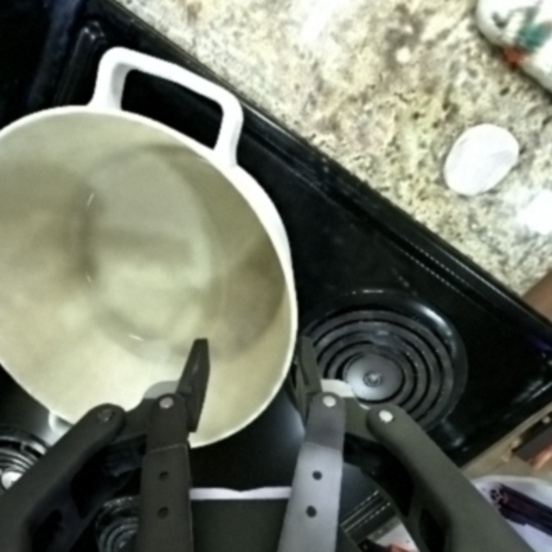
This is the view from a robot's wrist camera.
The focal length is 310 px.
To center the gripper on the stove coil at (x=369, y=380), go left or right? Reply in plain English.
Relative to the gripper, the stove coil at (x=369, y=380) is on the right.

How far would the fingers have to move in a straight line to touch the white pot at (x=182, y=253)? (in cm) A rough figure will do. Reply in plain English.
The distance separating the white pot at (x=182, y=253) from the fingertips is 17 cm.

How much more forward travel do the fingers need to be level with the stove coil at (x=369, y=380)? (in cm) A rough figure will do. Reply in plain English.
The stove coil at (x=369, y=380) lies ahead of the gripper tips, along the gripper axis, by 12 cm.

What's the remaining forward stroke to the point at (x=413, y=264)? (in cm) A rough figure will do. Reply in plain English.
Only counting the approach direction, the point at (x=413, y=264) is forward of the fingertip plane by 14 cm.

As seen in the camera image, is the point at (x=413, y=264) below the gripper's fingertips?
Nope.

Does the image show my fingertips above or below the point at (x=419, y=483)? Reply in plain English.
The fingertips appear above the point at (x=419, y=483) in the image.

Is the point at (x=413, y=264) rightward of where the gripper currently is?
yep

